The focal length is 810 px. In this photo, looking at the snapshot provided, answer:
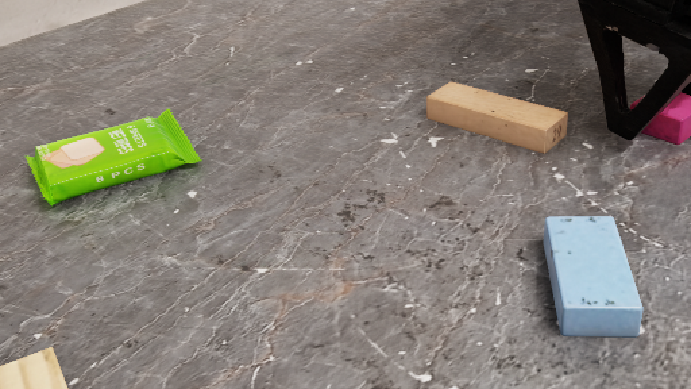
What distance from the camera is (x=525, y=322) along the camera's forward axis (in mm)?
312

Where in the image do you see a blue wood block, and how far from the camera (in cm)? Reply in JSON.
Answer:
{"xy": [591, 308], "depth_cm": 29.5}

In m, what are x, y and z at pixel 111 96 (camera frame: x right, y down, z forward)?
(-0.151, -0.063, 0.519)

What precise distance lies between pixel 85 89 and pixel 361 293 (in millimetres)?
287

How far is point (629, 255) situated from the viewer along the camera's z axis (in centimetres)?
34.4

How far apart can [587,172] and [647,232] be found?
5.6 cm

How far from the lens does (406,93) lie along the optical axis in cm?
49.6

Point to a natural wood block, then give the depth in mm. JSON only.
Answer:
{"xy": [533, 124], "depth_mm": 420}

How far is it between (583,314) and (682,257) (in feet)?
0.24

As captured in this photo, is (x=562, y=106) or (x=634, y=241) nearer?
(x=634, y=241)

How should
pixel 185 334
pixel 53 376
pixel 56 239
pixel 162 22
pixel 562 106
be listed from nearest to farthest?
1. pixel 53 376
2. pixel 185 334
3. pixel 56 239
4. pixel 562 106
5. pixel 162 22

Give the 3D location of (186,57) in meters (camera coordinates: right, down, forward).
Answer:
(-0.112, -0.097, 0.569)

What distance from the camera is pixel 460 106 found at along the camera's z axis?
1.458 feet

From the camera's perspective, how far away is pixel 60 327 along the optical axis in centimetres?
32.7

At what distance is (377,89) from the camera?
504 mm

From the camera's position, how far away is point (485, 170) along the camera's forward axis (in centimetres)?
41.2

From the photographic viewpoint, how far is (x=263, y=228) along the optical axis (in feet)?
1.24

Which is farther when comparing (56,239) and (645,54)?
(645,54)

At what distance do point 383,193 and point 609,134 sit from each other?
0.13 metres
